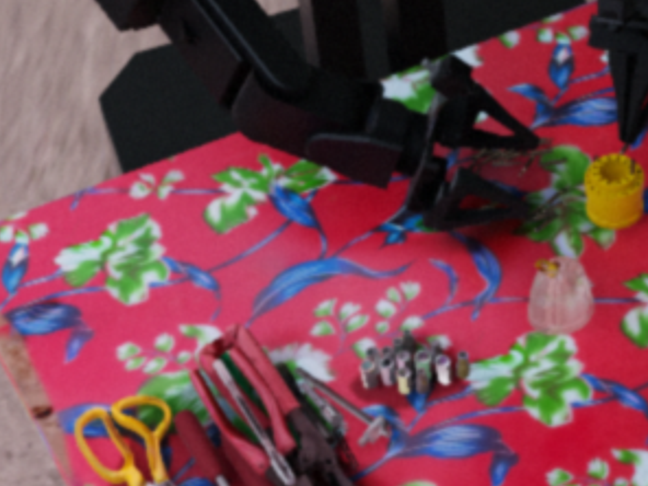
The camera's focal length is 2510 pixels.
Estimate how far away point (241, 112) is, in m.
2.183
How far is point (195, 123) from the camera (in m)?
3.041
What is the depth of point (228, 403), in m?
2.119
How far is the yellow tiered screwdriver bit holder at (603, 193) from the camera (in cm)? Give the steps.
Physical size ≈ 6.7 cm
Edge pixels: (614, 153), (614, 229)
Size in the image = 229 - 153 = 76 px
Depth = focal length · physical size / size in the image = 2510 · 6.7 / 76 = 221.3 cm
